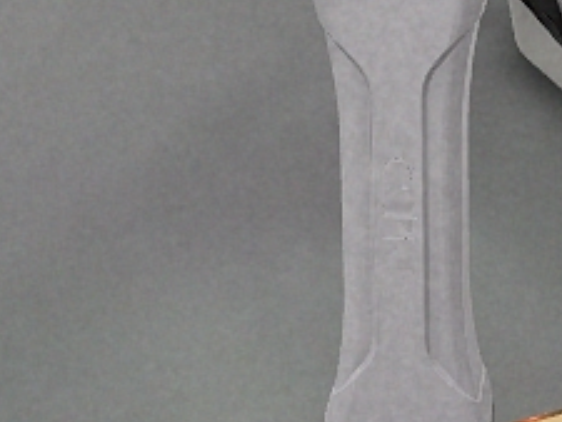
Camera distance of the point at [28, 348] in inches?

Around 31.0 inches

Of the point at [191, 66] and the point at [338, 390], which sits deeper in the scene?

The point at [191, 66]

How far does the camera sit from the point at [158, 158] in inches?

Around 34.7 inches

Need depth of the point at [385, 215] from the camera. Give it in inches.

Around 19.9 inches

